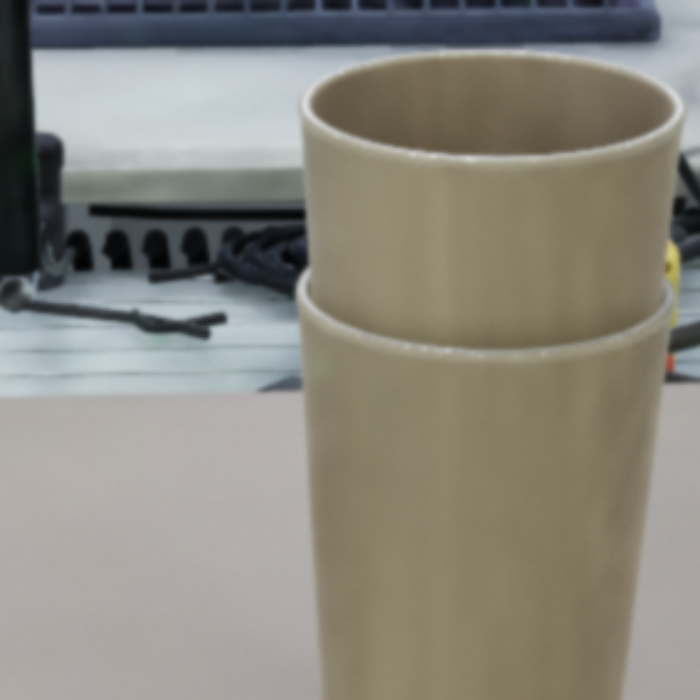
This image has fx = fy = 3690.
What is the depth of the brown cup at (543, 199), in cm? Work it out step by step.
Real span ≈ 8.3 cm
Edge pixels: (305, 199), (672, 199)
Span in the image = 672 - 305 = 367 px
Depth = focal length × real span / span in the image = 3690 × 8.3 / 367 = 83.5 cm
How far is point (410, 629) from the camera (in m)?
0.866
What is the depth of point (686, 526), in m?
1.145
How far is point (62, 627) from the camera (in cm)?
108.9
